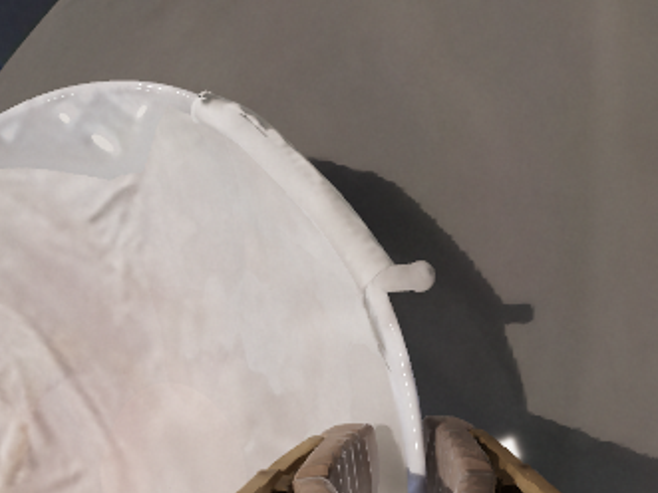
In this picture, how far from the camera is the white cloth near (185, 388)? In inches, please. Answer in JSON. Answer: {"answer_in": 10.1}
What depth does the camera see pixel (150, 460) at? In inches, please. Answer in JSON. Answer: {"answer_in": 10.2}
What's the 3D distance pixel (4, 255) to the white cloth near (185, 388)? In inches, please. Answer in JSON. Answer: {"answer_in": 4.9}
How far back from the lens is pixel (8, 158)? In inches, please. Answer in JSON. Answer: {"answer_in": 9.6}
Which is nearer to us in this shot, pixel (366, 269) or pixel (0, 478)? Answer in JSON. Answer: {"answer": "pixel (366, 269)"}
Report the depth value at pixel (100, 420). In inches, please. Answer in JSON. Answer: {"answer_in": 10.8}
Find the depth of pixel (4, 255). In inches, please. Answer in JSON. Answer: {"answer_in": 10.4}
